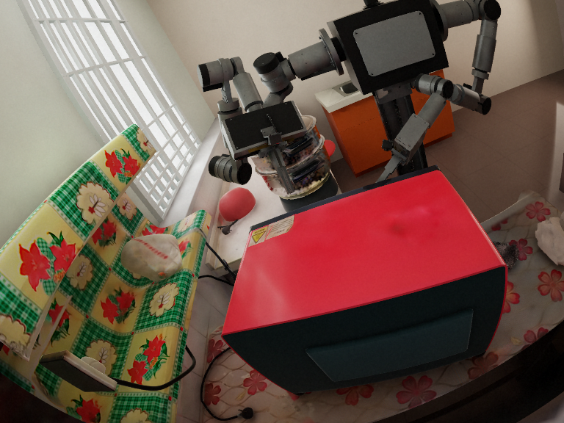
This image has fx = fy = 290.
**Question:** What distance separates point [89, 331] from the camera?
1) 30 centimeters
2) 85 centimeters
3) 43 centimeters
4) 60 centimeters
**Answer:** 4

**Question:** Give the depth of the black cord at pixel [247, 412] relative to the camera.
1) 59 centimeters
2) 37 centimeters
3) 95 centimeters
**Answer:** 1

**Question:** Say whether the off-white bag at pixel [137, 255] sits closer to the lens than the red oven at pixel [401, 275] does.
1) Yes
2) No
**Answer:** 2

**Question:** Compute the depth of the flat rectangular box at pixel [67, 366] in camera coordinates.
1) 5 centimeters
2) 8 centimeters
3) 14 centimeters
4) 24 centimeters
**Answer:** 4

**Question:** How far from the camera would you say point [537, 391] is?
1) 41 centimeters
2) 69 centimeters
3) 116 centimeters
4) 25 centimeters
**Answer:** 2

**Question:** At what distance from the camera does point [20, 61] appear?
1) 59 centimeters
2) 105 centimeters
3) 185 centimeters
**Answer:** 1

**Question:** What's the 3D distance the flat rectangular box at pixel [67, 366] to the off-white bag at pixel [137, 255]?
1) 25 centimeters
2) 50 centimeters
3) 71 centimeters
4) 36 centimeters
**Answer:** 2

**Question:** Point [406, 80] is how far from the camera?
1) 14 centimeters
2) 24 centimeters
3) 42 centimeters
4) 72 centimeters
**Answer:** 4

